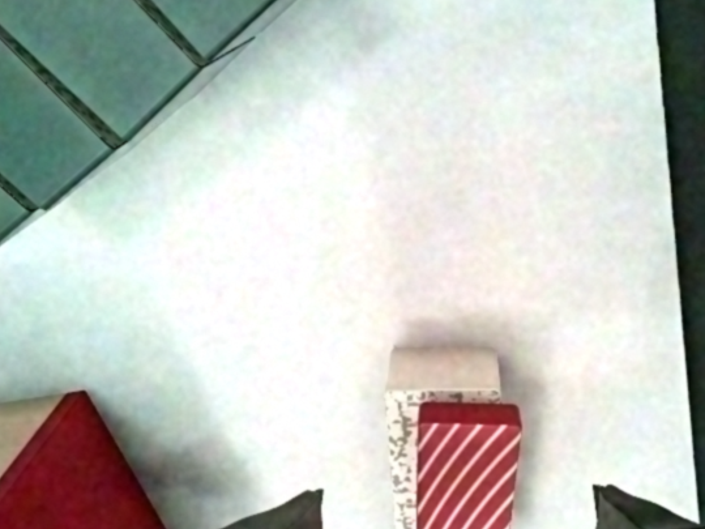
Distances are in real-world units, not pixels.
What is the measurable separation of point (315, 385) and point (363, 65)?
0.305ft

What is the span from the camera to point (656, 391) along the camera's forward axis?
6.93 inches

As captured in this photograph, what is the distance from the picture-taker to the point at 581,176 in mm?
150

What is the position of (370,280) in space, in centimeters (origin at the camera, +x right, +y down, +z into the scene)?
(0.5, 0.4, 17.2)

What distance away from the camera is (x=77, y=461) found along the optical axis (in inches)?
7.58

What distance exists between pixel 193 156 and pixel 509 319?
0.298 feet

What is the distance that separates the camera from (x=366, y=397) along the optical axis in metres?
0.191

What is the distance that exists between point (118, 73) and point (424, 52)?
0.205 feet

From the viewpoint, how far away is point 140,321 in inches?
7.43

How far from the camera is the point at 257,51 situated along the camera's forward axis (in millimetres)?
149

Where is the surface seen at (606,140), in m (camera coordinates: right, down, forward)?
(0.060, -0.029, 0.145)

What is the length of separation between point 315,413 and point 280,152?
0.082 meters

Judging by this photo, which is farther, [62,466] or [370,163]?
[62,466]

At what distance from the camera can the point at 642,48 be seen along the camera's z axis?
135 mm

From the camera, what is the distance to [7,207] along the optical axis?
13.4 cm

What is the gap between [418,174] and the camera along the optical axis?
15.6cm

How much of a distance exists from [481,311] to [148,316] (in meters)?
0.092

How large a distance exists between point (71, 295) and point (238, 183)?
60 millimetres

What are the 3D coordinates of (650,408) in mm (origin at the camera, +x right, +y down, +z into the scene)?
(90, 44, 179)
